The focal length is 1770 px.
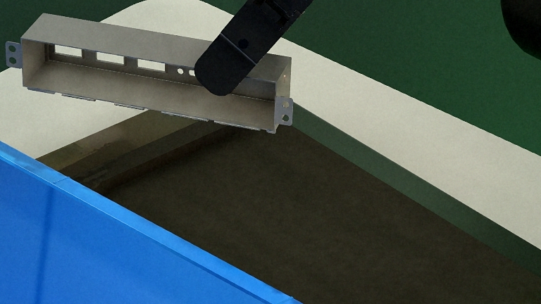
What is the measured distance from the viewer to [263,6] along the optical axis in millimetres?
754

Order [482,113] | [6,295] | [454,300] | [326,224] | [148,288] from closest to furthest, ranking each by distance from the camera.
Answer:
[148,288], [6,295], [454,300], [326,224], [482,113]

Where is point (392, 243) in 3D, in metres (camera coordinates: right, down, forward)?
(0.084, 0.063, 1.214)

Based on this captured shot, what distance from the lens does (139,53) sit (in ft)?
2.648

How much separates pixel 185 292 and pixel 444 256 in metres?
0.527

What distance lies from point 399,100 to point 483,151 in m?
0.098

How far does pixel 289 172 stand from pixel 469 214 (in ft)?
0.460

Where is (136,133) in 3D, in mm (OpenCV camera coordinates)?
(-101, -14, 1335)

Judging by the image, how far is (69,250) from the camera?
2.409 feet

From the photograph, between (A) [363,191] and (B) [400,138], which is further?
(B) [400,138]

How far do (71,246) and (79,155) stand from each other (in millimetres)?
588

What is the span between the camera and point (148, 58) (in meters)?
0.803

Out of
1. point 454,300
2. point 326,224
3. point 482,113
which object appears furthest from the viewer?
point 482,113

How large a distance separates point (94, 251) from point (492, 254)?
522mm

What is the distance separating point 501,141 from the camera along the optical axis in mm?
1400

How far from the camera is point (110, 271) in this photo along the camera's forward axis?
0.720 meters

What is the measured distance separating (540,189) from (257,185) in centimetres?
22.3

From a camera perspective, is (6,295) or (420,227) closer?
(6,295)

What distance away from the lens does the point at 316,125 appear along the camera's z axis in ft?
4.399

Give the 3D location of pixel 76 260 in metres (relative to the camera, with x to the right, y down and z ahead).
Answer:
(-0.080, 0.045, 0.733)

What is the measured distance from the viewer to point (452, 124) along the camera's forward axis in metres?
1.423

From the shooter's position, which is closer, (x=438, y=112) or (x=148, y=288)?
(x=148, y=288)

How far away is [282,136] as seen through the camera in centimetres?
133.2
